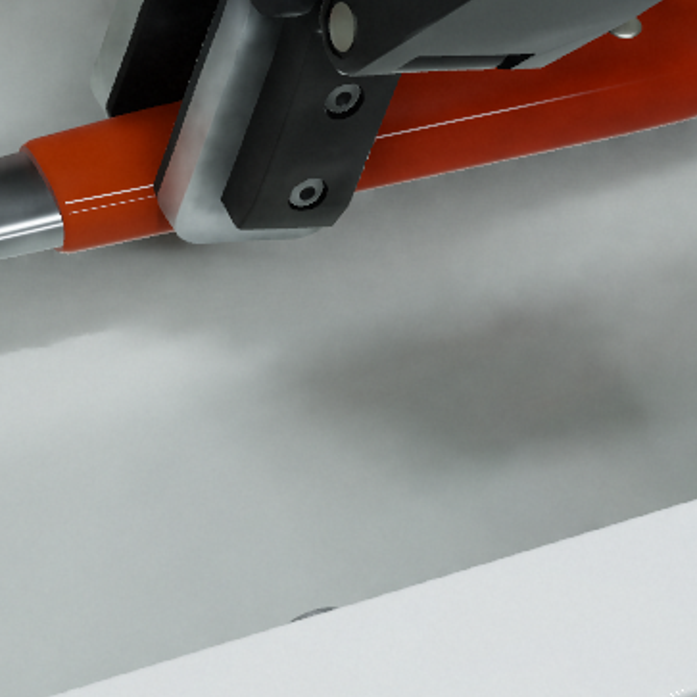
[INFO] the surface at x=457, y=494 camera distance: 577 millimeters
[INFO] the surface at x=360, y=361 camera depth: 589 millimeters
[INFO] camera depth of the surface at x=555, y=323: 593 millimeters
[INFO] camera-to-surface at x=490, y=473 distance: 579 millimeters
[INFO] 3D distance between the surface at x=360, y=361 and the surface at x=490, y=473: 23 millimeters
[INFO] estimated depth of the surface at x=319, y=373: 588 millimeters
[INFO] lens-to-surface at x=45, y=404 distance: 585 millimeters
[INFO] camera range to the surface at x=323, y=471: 579 millimeters
